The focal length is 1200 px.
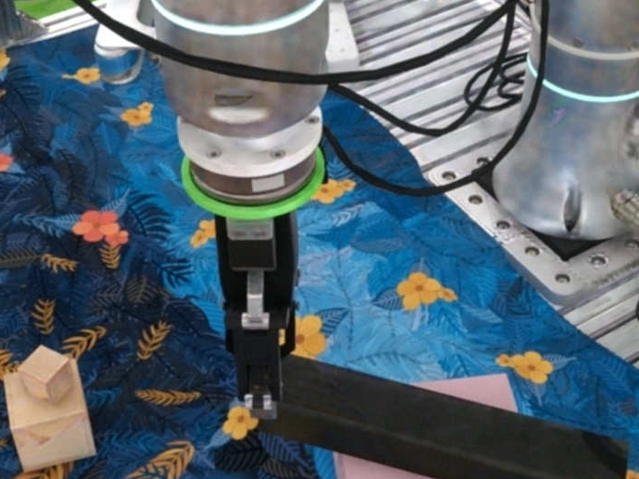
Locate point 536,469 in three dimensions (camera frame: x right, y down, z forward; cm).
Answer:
(15.4, 16.4, 85.1)

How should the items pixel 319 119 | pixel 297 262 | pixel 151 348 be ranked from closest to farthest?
pixel 319 119
pixel 297 262
pixel 151 348

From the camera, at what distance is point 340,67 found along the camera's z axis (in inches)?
54.59

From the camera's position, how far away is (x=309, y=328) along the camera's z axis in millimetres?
1098

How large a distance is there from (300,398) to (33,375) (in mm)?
221

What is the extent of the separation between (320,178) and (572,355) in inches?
16.79

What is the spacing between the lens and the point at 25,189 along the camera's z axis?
126.3 centimetres

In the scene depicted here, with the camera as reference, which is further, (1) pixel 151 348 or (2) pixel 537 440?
(1) pixel 151 348

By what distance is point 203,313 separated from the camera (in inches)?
44.42

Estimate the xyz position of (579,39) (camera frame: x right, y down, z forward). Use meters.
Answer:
(0.225, -0.173, 1.036)

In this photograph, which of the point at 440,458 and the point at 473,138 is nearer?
the point at 440,458

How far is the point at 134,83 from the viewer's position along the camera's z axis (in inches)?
55.01

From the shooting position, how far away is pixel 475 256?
3.847 feet

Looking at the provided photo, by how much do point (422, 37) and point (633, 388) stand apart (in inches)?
22.76

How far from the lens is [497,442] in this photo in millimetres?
869

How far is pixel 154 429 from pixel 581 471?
37.4cm

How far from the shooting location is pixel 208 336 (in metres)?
1.107
